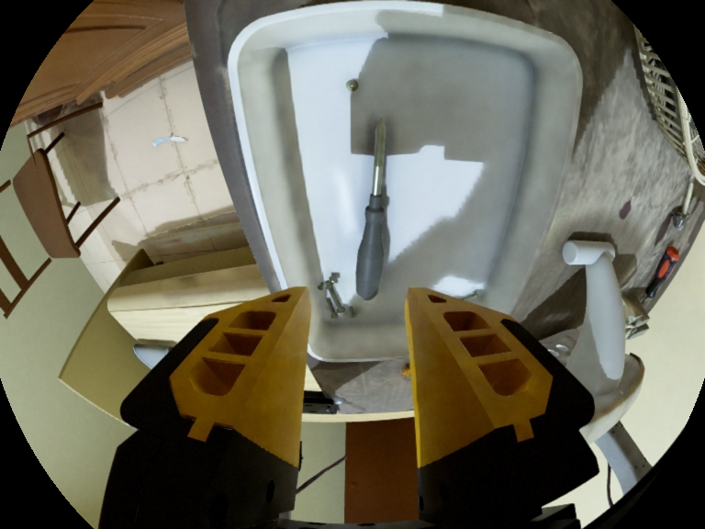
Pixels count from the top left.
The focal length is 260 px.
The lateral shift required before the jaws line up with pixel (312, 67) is 22 mm to the left.
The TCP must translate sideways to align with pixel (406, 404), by 98 mm to the right.
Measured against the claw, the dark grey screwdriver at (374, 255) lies right.
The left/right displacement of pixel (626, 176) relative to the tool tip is 249 mm to the right.
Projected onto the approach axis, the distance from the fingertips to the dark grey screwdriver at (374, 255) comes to 66 mm.
